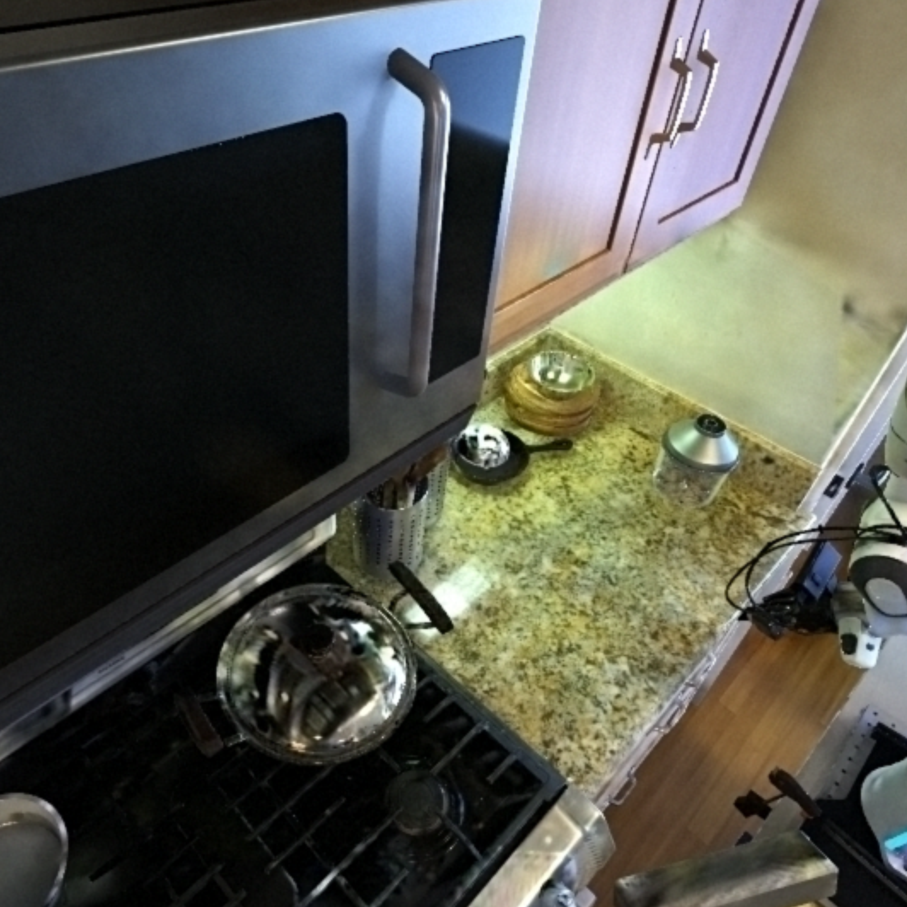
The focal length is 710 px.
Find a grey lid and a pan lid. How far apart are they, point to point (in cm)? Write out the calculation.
Grey lid: at (686, 445), depth ~ 129.6 cm
Pan lid: at (283, 665), depth ~ 94.7 cm
Gap across the image ~ 73.9 cm
Depth gap = 129.6 - 94.7 = 34.9 cm
Straight-line distance = sqrt(gap across the image**2 + depth gap**2) = sqrt(73.9**2 + 34.9**2) = 81.7 cm
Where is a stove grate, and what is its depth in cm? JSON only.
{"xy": [430, 674], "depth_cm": 106.0}
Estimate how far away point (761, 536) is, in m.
1.32
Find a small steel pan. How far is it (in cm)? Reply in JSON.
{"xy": [7, 861], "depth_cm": 85.0}
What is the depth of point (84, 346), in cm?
37.7
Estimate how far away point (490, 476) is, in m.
1.41
